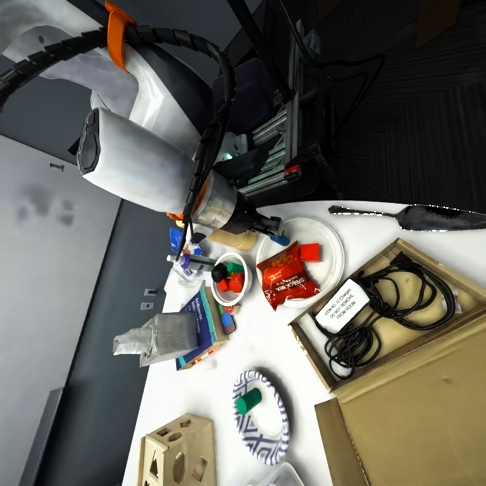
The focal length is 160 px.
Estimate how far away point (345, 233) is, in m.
0.358
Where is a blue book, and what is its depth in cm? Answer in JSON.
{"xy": [202, 302], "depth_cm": 55.9}
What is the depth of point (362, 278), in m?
0.302
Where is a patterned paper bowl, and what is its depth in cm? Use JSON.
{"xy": [266, 428], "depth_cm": 37.1}
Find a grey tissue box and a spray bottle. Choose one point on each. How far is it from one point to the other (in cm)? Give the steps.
Grey tissue box: at (181, 328), depth ≈ 50.7 cm
Spray bottle: at (195, 265), depth ≈ 52.6 cm
Offset in the image plane ≈ 19.7 cm
Depth offset = 52.6 - 50.7 = 1.9 cm
Distance = √(offset in the image plane² + depth offset²) = √(19.7² + 1.9²) = 19.8 cm
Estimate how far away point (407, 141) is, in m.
0.952
